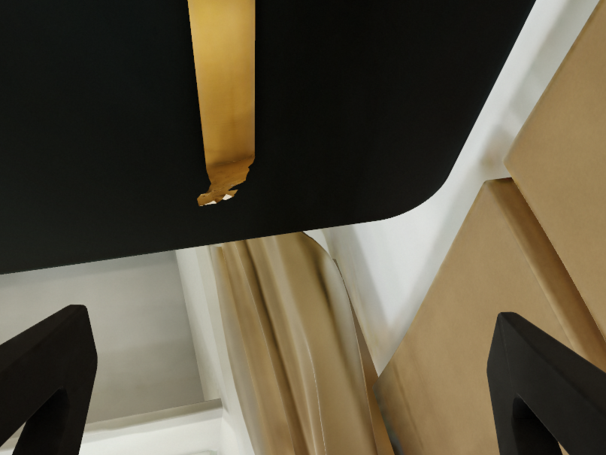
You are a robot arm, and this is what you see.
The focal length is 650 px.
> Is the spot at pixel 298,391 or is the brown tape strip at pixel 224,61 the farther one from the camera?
spot at pixel 298,391
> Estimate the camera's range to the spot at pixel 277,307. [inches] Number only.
35.4
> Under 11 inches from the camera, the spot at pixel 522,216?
no
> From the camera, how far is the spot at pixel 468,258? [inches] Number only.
22.6
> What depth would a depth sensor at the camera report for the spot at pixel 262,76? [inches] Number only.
20.4
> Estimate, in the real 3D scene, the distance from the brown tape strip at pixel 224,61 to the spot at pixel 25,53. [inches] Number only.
5.3
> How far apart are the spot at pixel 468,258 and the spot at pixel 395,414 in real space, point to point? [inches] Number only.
11.8
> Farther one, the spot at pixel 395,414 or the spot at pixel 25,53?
spot at pixel 395,414
